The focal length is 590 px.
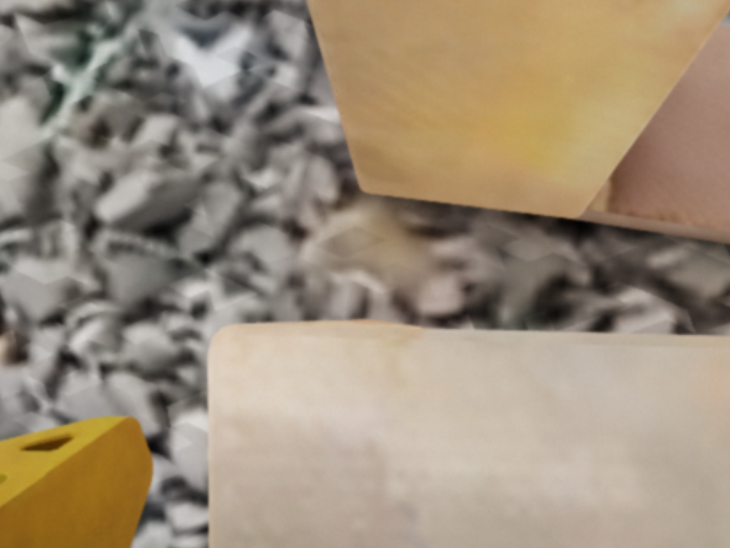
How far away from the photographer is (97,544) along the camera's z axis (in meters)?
0.09

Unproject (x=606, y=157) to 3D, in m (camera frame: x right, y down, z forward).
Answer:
(0.043, -0.020, 0.104)

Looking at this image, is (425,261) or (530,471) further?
(425,261)

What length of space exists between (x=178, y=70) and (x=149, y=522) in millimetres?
140

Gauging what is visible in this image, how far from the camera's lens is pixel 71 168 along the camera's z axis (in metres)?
0.19

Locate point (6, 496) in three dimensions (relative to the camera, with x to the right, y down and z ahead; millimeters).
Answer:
(-42, 27, 70)

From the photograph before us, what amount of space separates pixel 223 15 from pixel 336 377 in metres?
0.16

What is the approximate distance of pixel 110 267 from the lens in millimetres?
189

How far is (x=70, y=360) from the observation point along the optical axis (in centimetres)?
19.0

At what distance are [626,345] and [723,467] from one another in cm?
1.4

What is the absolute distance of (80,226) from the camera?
193 mm

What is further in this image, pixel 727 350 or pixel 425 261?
pixel 425 261

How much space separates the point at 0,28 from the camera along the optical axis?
0.20 m

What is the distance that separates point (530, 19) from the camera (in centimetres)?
6.9

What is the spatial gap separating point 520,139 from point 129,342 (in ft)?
0.45

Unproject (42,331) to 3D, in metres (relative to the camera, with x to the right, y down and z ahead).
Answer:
(-0.101, 0.019, 0.191)

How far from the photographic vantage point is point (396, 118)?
10.2 cm

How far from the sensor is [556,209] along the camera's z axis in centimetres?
13.9

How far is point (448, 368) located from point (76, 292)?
16.8cm

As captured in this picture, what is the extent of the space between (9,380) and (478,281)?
151mm
